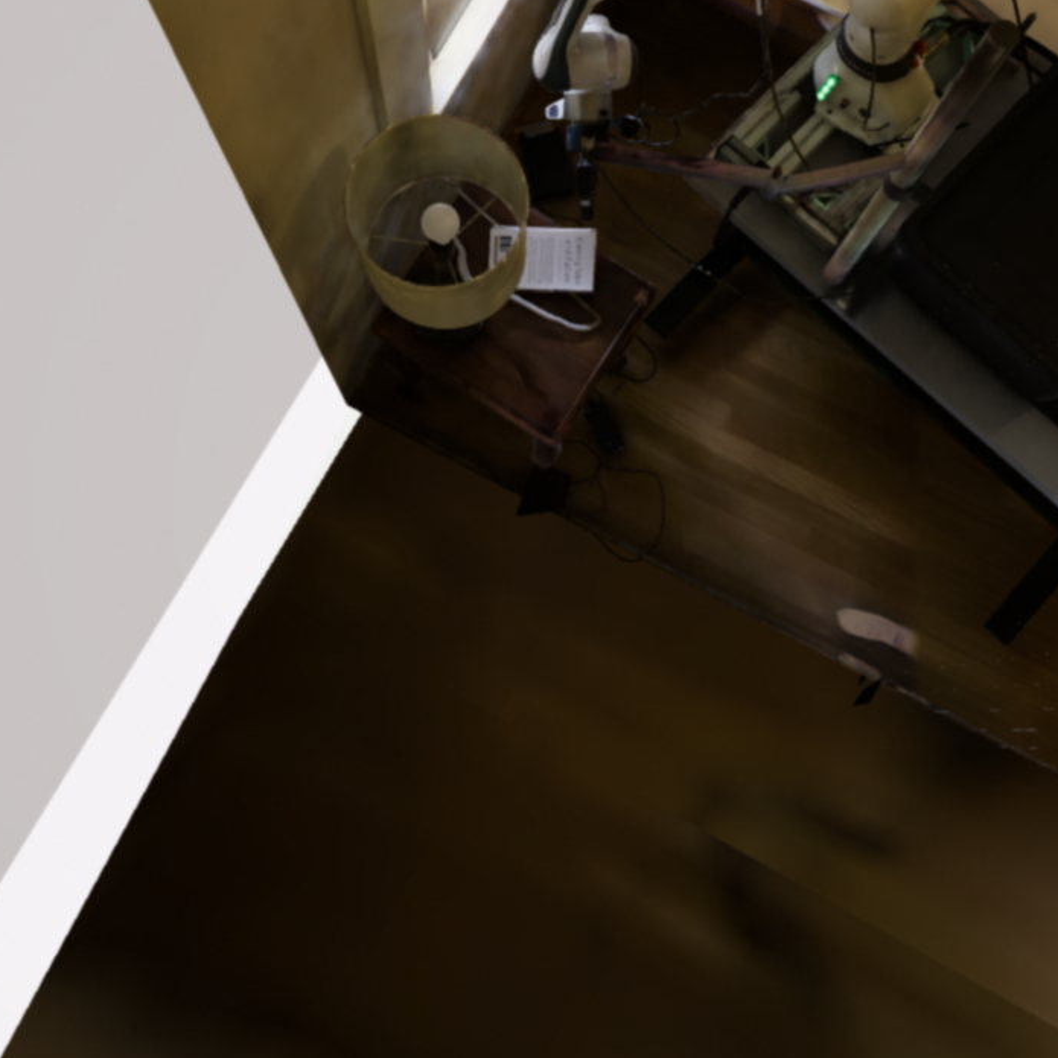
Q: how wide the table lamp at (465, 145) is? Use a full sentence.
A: Side to side, the width of the table lamp at (465, 145) is about 0.32 meters.
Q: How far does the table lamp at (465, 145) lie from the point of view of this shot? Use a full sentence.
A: Seen from the camera, the table lamp at (465, 145) lies at a depth of 1.98 meters.
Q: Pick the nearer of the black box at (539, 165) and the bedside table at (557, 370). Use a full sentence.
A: Looking at the black box at (539, 165) and the bedside table at (557, 370), the camera sits closer to the bedside table.
